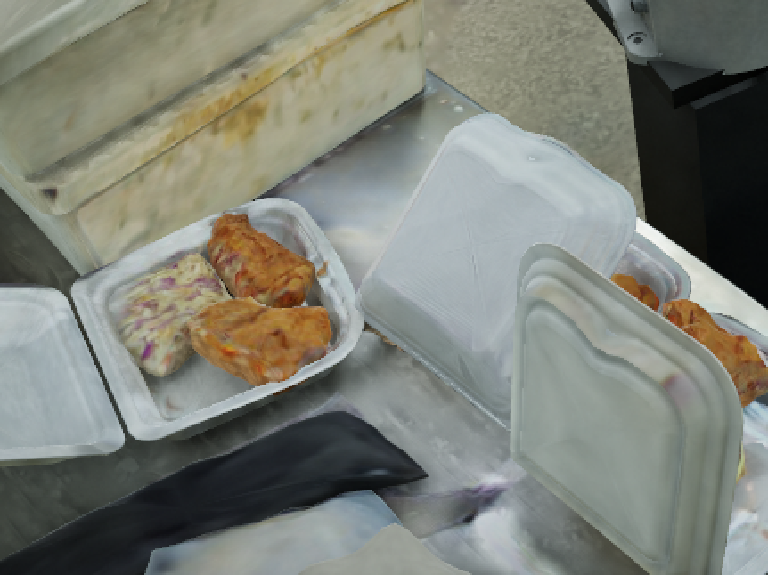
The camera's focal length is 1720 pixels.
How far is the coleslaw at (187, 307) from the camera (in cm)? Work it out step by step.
Actual size ≈ 9.0 cm
Edge pixels: (123, 341), (226, 287)
Size in pixels = √((226 - 123)² + (341 - 287)²) = 116 px
Distance from the camera = focal length · actual size / size in pixels = 1720 · 9.0 / 116 = 133.4 cm
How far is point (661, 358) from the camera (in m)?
0.98
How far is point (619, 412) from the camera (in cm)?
100.5
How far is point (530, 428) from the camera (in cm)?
109.2
